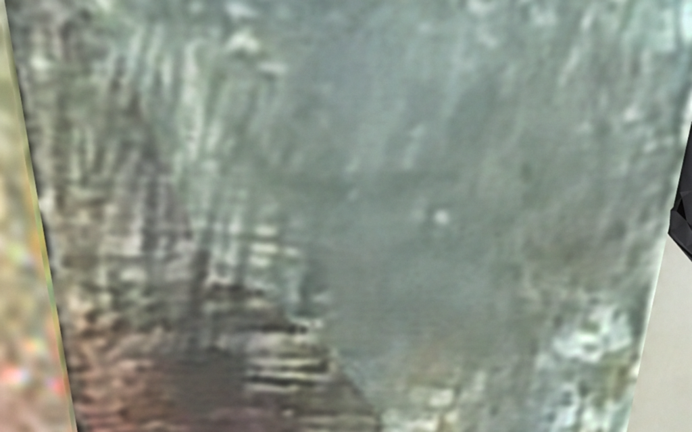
[request] Which of the surface at <682, 419> and the surface at <121, 108> is the camera farther from?
[reply] the surface at <682, 419>
[request] How far does the camera sit from the surface at <425, 388>? Roughly is fine. Spell it out.
[reply] eleven centimetres
[request] Estimate depth: the surface at <134, 182>. Roughly is fine. Spell it out.
[reply] nine centimetres
[request] The surface at <502, 22> is how far from the surface at <425, 388>? Roughly is fine. Spell it out.
[reply] five centimetres
[request] Does the surface at <502, 22> lie beyond 5.5 centimetres of the camera? Yes or no?
[reply] yes
[request] how far is it the surface at <134, 182> to the surface at <350, 379>
Roughly is fine. Spell it out.
[reply] four centimetres
